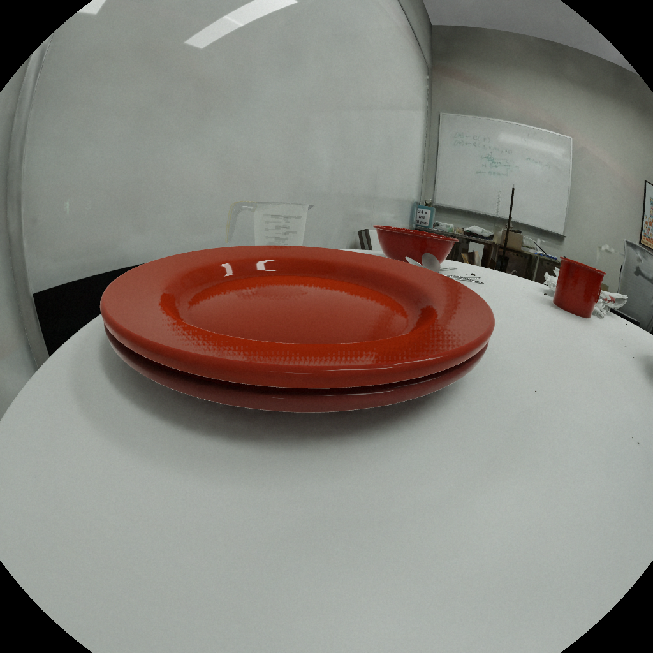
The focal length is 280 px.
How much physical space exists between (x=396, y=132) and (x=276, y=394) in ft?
5.157

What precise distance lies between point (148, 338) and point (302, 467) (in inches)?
2.57

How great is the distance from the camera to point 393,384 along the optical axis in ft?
0.278

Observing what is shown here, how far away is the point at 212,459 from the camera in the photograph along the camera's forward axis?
0.079m

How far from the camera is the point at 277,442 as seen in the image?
9.0 cm

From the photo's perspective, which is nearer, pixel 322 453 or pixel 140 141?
pixel 322 453

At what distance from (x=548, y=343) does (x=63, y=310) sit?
1.854ft

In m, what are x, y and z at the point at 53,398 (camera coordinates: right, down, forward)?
(-0.129, 0.034, 0.082)

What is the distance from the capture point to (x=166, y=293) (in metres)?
0.161

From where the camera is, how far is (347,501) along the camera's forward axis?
0.230 feet

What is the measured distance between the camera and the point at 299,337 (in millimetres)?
141

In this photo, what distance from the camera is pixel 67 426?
7.2cm

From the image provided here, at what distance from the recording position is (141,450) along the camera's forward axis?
75mm

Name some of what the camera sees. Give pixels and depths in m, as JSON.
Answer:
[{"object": "red mug", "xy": [578, 284], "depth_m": 0.297}, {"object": "red plate", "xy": [210, 297], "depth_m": 0.187}, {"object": "clear plastic cup", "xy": [275, 220], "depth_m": 0.346}]

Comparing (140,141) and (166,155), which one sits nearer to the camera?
(140,141)

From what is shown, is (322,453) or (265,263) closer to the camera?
(322,453)

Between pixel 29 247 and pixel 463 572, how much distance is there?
0.462m

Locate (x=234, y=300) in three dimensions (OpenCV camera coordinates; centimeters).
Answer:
(-6.2, -1.7, 17.9)
